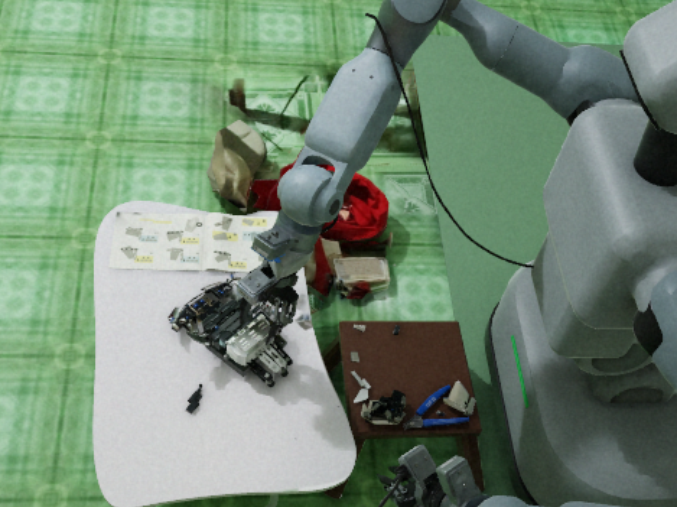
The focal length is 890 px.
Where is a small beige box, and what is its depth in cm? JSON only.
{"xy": [368, 267], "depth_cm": 205.9}
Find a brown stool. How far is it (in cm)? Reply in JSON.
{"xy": [433, 358], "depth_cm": 178.8}
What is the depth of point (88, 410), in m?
1.809
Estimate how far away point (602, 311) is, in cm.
131.0
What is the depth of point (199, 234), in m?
1.767
